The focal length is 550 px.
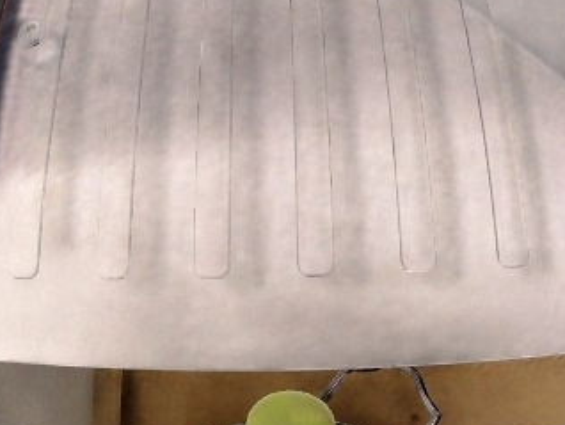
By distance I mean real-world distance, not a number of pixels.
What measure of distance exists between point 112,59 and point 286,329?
6.3 centimetres

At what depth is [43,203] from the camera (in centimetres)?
9.6

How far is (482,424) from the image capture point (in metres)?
0.176

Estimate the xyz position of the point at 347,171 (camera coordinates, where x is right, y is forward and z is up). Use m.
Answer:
(0.012, 0.097, 0.007)

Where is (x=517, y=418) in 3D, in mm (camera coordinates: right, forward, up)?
(85, 175, -73)

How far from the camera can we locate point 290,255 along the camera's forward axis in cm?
9.4

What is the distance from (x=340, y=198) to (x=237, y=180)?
18mm

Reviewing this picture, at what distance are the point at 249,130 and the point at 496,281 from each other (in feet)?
0.171

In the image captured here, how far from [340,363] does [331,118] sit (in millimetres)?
44

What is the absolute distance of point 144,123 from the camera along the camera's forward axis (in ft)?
0.329

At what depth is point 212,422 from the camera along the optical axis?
0.597 ft

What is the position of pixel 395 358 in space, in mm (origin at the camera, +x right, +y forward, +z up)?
(19, 89, -24)

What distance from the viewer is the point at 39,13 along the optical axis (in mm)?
108

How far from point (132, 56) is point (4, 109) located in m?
0.029

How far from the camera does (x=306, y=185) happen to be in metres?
0.096

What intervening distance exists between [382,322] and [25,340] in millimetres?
63

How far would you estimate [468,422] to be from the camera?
0.176 m

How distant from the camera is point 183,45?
0.343 ft
